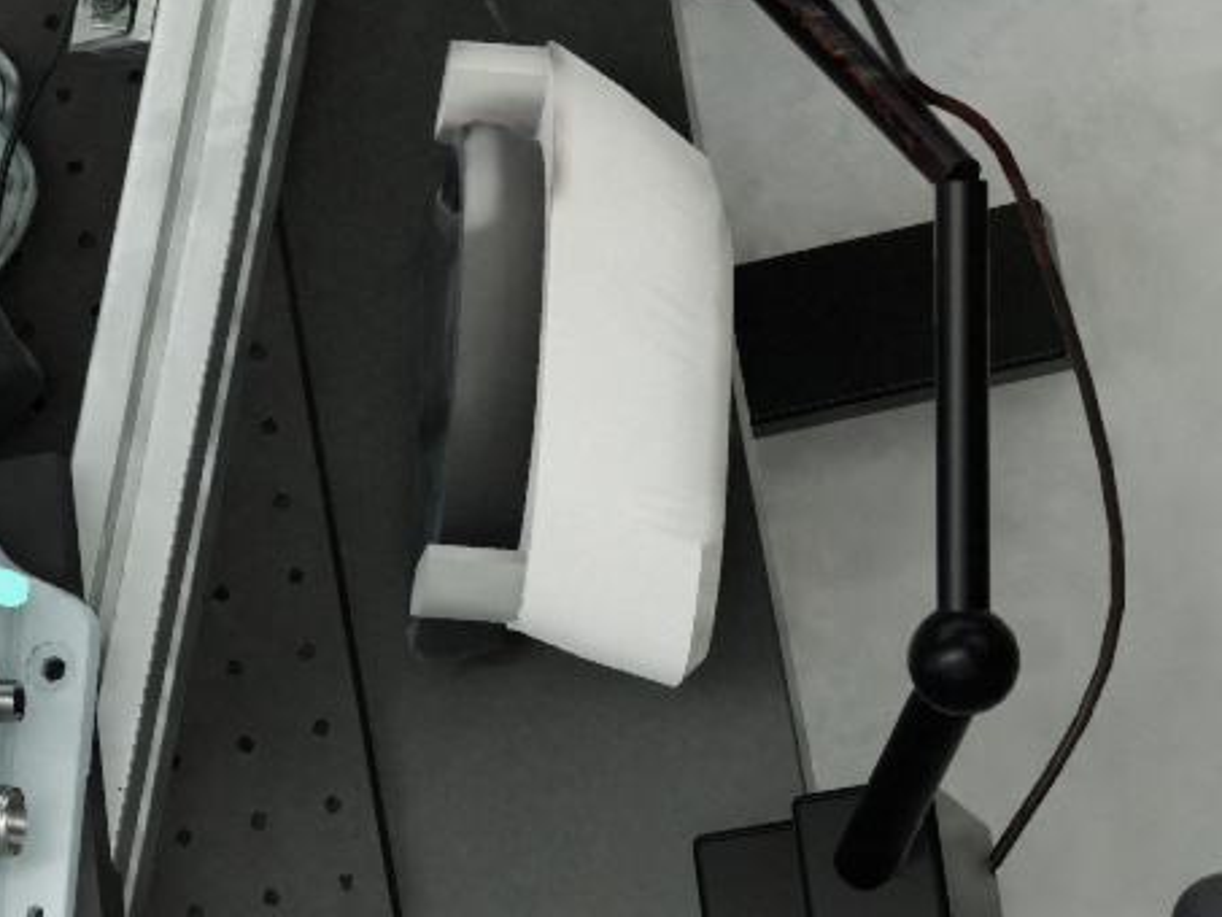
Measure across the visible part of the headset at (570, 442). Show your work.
Actual span ≈ 18.0 cm
Edges: (562, 649), (585, 64)
Span in the image = √((585 - 562)² + (649 - 64)²) = 585 px
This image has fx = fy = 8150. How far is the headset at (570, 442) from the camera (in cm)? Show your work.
Depth = focal length · actual span / span in the image = 8150 · 18.0 / 585 = 250.8 cm
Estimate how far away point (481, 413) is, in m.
2.463
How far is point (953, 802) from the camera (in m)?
2.530
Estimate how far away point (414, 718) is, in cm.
260.0
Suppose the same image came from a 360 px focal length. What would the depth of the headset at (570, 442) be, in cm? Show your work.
Depth = focal length · actual span / span in the image = 360 · 18.0 / 585 = 11.1 cm
